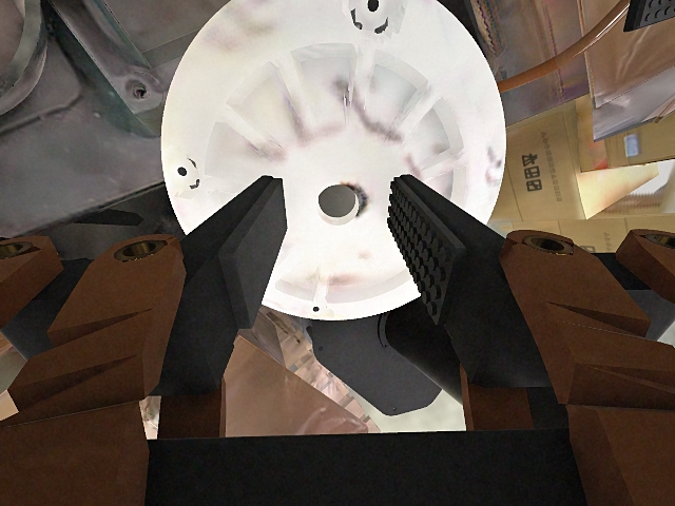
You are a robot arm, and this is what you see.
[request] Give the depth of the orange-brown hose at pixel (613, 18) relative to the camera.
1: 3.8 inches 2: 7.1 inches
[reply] 2
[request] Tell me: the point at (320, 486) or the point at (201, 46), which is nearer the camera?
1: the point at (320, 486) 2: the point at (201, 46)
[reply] 1
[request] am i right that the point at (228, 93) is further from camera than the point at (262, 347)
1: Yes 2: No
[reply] 2
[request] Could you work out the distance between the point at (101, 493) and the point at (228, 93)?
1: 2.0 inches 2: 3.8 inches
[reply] 2
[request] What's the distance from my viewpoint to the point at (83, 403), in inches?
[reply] 0.7 inches.
